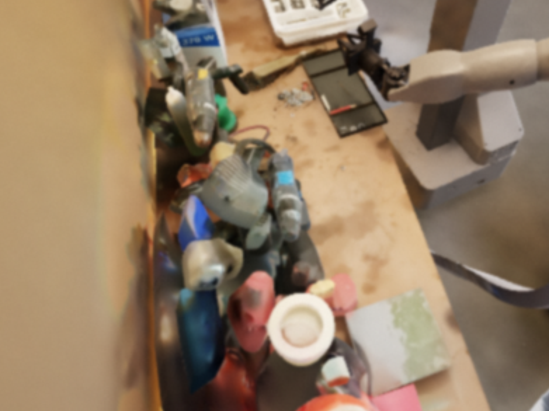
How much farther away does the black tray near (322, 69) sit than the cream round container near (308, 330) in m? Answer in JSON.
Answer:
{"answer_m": 0.601}
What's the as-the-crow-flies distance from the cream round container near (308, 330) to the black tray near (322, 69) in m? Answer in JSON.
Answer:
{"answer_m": 0.902}
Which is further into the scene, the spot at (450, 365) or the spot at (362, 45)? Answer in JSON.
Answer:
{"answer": "spot at (362, 45)"}
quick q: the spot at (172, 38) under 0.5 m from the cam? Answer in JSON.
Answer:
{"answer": false}
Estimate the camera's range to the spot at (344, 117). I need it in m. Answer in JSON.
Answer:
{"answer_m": 1.239}
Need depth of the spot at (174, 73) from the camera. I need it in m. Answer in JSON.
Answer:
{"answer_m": 1.182}
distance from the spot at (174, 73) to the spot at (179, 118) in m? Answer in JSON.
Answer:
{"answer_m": 0.159}
